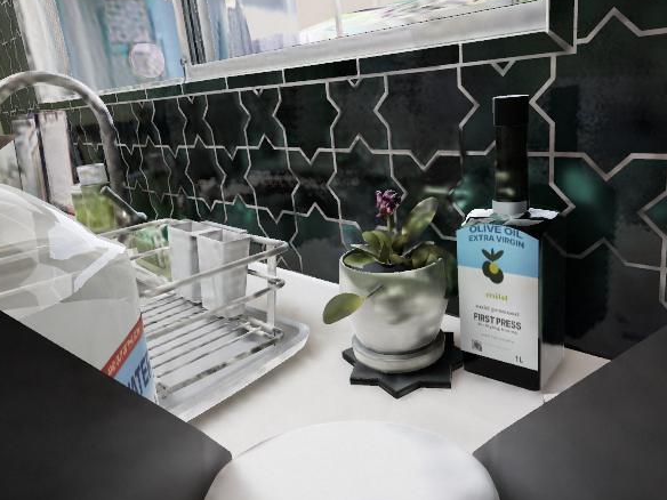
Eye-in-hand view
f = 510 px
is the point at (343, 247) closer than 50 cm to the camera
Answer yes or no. no
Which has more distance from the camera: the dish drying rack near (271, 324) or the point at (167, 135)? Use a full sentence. Of the pair the point at (167, 135) and the dish drying rack near (271, 324), the one farther out is the point at (167, 135).
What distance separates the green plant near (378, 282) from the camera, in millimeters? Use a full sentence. Along the camera's viewing axis, the green plant near (378, 282) is 493 mm out.
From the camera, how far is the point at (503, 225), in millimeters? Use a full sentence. The distance from the camera to the point at (503, 225) is 456 mm.
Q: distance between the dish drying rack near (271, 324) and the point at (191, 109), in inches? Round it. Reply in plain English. Straight-line distance, the dish drying rack near (271, 324) to the point at (191, 109): 22 in.
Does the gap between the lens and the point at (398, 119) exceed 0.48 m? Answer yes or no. yes
